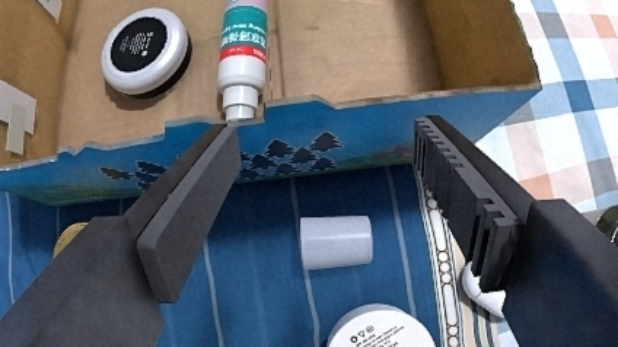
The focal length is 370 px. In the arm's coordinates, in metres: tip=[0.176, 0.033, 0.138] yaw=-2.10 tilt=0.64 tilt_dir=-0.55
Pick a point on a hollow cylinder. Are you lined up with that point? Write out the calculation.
Hollow cylinder: at (327, 234)
Going straight down, the gripper lands at: (328, 213)
Offset right in the picture: about -0.002 m
Offset up in the picture: about -0.016 m
Picture right, in the arm's axes = (cos(yaw), sin(yaw)) = (cos(-2.10), sin(-2.10)) = (-0.505, -0.863)
Picture up, in the arm's axes = (-sin(yaw), cos(yaw)) = (0.863, -0.505)
Move = offset right * picture right + offset up * picture up = -0.002 * (-0.505, -0.863) + (-0.016) * (0.863, -0.505) = (-0.013, 0.010) m
Goal = tip + move = (0.176, 0.033) + (-0.013, 0.010) = (0.163, 0.043) m
Length of the move = sqrt((-0.013)^2 + 0.010^2) = 0.016 m
Lined up (within 0.02 m)? 0.016 < 0.02, so yes
